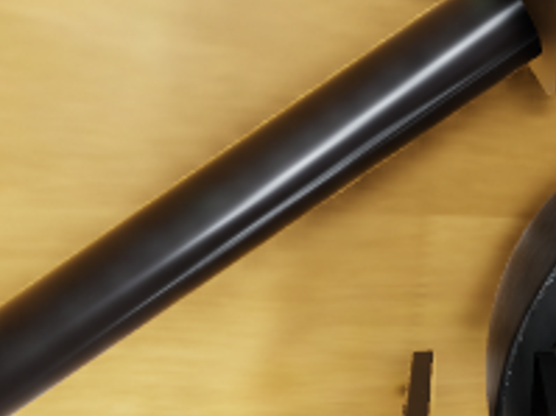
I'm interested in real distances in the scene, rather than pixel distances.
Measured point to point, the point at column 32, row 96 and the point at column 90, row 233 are 4.4 cm apart.
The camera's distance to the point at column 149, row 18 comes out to 18.0 cm.
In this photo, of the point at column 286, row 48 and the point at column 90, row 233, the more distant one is the point at column 90, row 233.
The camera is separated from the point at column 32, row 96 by 19.1 cm.
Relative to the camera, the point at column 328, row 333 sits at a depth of 21.7 cm.
